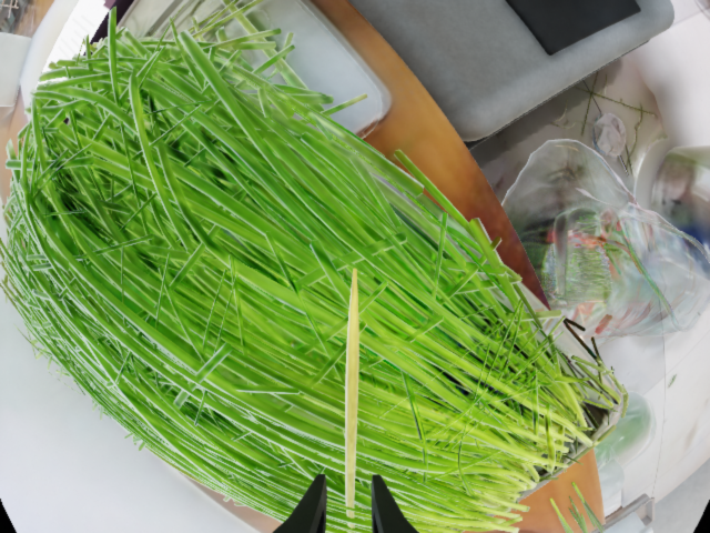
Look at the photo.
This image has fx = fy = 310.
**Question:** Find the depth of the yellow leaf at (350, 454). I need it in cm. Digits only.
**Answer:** 11.2

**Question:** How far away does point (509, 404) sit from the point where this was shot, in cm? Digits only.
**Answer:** 14.1

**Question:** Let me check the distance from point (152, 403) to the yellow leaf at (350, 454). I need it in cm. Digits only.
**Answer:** 9.5

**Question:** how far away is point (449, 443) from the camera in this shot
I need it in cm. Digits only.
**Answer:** 13.3

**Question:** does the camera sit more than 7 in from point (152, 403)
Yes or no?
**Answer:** no

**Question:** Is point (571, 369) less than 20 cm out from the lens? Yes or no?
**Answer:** yes

